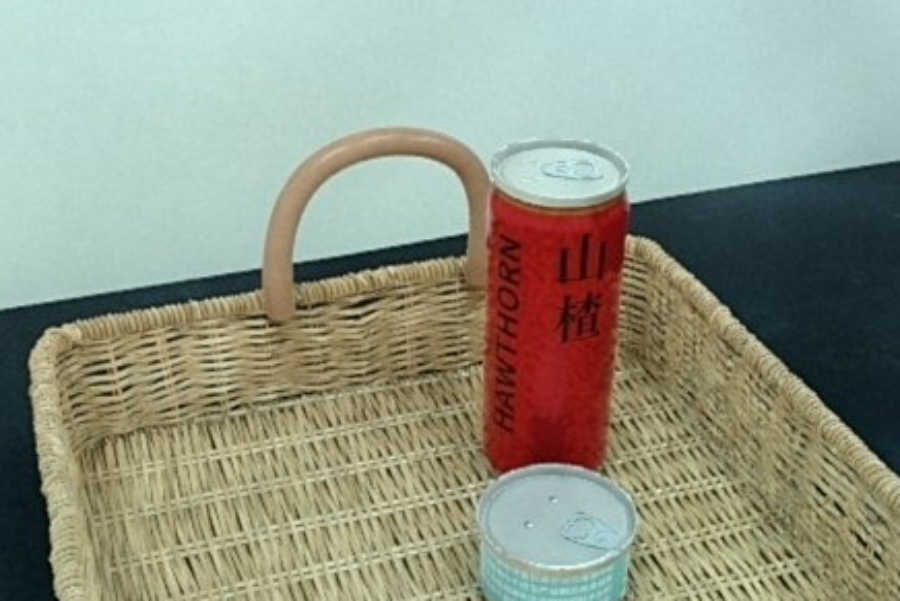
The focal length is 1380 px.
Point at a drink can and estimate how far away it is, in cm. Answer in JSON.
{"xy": [550, 325], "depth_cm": 53.5}
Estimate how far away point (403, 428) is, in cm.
62.3
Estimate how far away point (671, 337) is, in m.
0.65
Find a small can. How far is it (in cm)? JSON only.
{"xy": [562, 550], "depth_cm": 51.0}
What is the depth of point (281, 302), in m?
0.59
